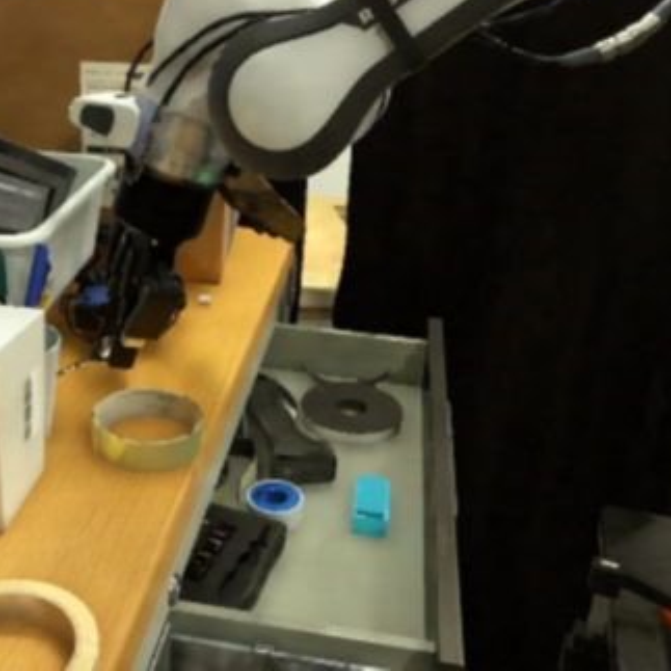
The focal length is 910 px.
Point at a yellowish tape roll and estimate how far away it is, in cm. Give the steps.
Position in the image: (194, 416)
Endpoints: (94, 431), (203, 431)
Apparent size = 203 - 94 = 109 px
True size ~ 7.9 cm
Depth = focal length * true size / apparent size = 910 * 7.9 / 109 = 66.0 cm
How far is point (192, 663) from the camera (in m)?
0.652
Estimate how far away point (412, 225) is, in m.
1.401
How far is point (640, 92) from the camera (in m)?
1.255
